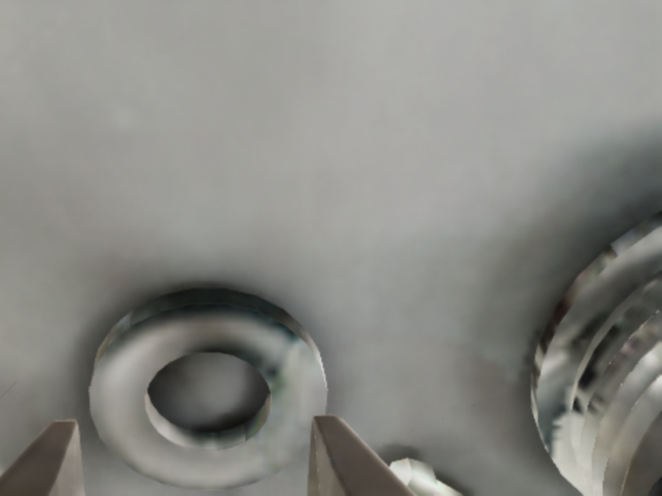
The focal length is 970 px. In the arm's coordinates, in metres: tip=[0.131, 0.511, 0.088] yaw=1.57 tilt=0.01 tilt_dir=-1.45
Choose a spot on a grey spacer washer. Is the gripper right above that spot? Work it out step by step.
Grey spacer washer: at (117, 365)
Spot straight below the gripper: (197, 354)
Error right in the picture: about -0.011 m
Error up in the picture: about 0.002 m
Picture right, in the arm's axes = (cos(yaw), sin(yaw)) = (cos(1.57), sin(1.57)) = (0.001, 1.000)
Picture up, in the arm's axes = (-sin(yaw), cos(yaw)) = (-1.000, 0.001)
Move = error right * picture right + error up * picture up = -0.011 * (0.001, 1.000) + 0.002 * (-1.000, 0.001) = (-0.002, -0.011) m
Target = tip + move = (0.131, 0.511) + (-0.002, -0.011) = (0.129, 0.500) m
Distance to move = sqrt((-0.002)^2 + (-0.011)^2) = 0.011 m
Lined up (within 0.02 m)? 0.011 < 0.02, so yes
